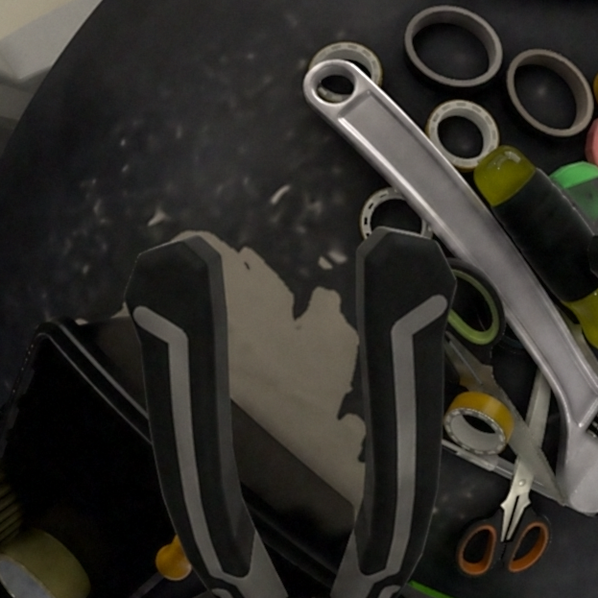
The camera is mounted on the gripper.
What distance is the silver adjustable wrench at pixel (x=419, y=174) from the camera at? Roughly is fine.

17 centimeters.

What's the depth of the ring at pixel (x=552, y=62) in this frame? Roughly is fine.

16 centimeters.

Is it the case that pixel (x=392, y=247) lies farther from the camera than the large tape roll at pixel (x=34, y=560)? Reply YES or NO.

NO.

